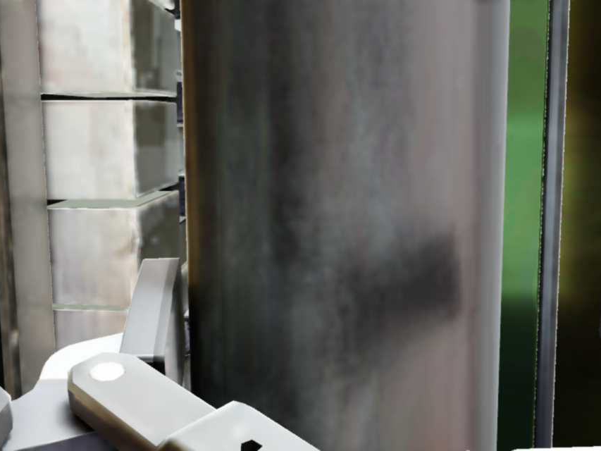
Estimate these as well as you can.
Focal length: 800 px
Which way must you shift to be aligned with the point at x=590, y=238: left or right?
right

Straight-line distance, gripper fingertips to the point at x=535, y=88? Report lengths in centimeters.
30.6 cm

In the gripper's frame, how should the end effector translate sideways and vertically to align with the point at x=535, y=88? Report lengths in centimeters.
right: 13.5 cm / down: 2.0 cm

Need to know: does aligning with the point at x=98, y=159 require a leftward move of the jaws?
yep

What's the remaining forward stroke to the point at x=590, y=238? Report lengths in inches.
10.2 in

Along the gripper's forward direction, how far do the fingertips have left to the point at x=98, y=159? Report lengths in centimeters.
1.8 cm

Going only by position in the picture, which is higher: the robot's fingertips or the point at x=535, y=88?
the point at x=535, y=88

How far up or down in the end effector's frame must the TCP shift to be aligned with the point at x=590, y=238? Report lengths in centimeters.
down: 10.4 cm

